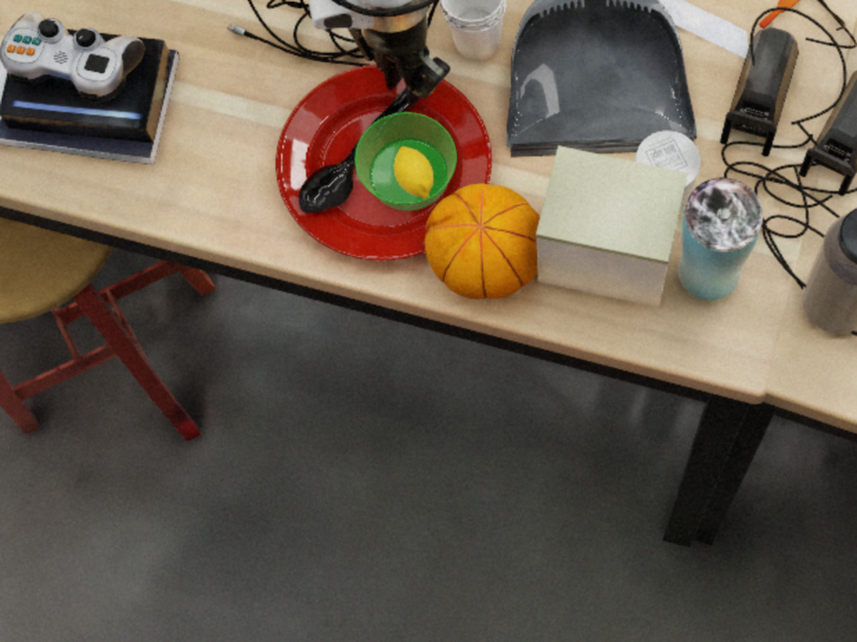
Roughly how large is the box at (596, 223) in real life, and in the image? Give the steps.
Physical size ≈ 15.0 cm
Endpoints: (541, 211), (674, 240)
Size in pixels = √((674 − 541)² + (240 − 211)²) = 136 px
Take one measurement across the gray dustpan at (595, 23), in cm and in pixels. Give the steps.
Physical size ≈ 18.9 cm
Endpoints: (517, 27), (672, 21)
Size in pixels = √((672 − 517)² + (27 − 21)²) = 155 px
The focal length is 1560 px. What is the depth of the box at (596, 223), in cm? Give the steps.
Depth = focal length × physical size ÷ size in pixels = 1560 × 15.0 ÷ 136 = 172.1 cm
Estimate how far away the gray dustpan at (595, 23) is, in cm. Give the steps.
Depth = focal length × physical size ÷ size in pixels = 1560 × 18.9 ÷ 155 = 190.2 cm
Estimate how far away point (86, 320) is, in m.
2.836
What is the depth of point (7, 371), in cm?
280.1
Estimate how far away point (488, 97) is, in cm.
193.5
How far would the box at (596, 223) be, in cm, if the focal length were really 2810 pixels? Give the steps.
Depth = focal length × physical size ÷ size in pixels = 2810 × 15.0 ÷ 136 = 309.9 cm
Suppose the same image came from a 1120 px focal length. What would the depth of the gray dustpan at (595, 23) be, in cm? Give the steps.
Depth = focal length × physical size ÷ size in pixels = 1120 × 18.9 ÷ 155 = 136.6 cm
